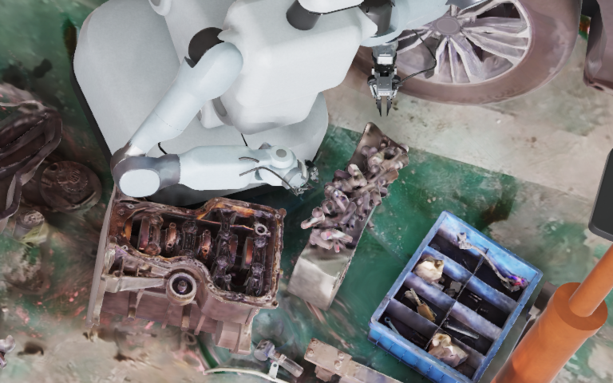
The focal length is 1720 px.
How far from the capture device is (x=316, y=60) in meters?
4.024

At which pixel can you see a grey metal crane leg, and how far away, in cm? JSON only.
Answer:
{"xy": [361, 373], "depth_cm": 436.0}

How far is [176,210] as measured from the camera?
166.72 inches

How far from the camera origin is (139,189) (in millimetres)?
4042

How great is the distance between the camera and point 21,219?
14.417ft

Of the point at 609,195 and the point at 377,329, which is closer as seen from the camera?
the point at 609,195

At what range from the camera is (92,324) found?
427.8 centimetres

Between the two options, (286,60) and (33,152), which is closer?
(286,60)

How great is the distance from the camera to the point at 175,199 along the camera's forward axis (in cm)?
446.8

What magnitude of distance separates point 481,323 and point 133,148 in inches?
44.18

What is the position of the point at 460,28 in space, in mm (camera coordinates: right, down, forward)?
(424, -448, 4732)

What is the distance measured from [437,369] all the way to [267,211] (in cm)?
62.3

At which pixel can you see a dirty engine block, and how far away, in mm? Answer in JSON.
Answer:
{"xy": [130, 278], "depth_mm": 4120}

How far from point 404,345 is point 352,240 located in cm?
30.5

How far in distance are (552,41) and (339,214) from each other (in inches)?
30.74

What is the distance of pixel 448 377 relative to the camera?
175.66 inches

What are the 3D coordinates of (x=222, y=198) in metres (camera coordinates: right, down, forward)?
(-0.209, 0.017, 4.285)

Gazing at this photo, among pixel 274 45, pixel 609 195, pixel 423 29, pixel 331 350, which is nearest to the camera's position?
pixel 609 195

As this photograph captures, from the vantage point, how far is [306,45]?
156.88 inches
